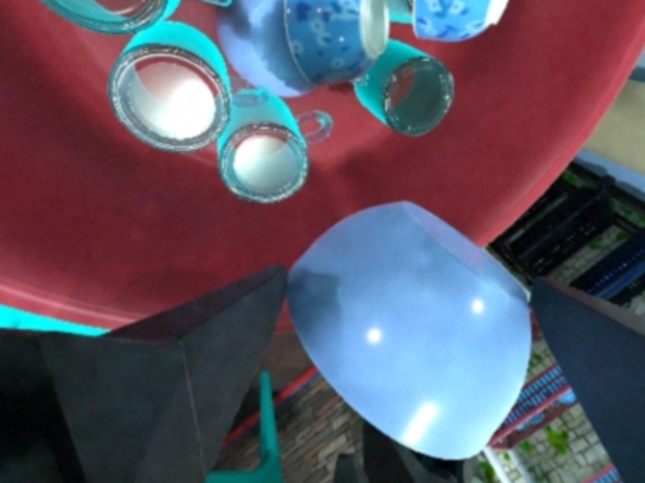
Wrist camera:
Operator: Does reaching the blue patterned bowl located at (334,5) mean moving the hand left or right?
Robot: left
Operator: Work out how far the gripper fingertips are from the cup located at (398,101). (Unit: centimetres)
Robot: about 17.9 cm
Operator: As the gripper's camera sees it, which way, up or down, to aim at the blue patterned bowl located at (334,5)?
Robot: up
